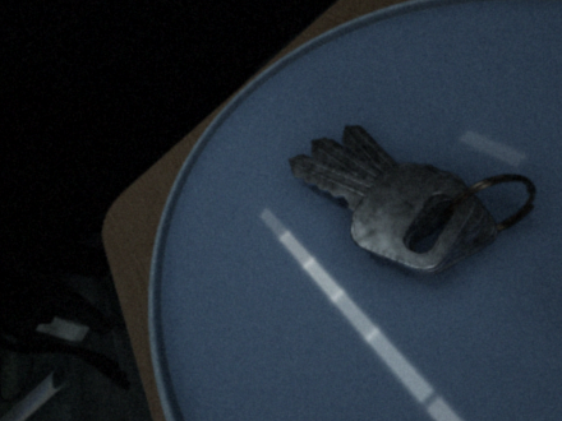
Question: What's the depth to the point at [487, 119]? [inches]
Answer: 2.8

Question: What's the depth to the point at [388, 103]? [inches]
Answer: 3.4

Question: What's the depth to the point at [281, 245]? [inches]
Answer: 3.2

